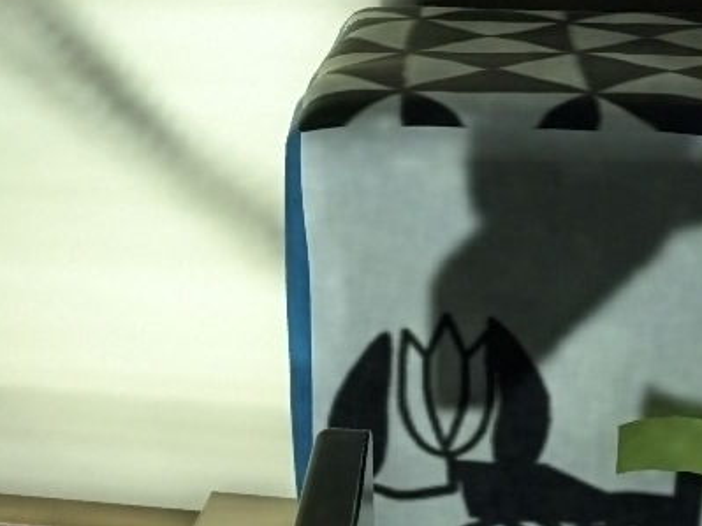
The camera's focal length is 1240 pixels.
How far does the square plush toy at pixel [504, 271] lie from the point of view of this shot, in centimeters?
16.7

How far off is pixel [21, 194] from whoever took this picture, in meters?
0.263

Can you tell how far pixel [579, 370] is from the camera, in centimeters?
17.1

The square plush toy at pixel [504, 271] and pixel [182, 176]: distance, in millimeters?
107

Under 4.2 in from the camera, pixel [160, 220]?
no

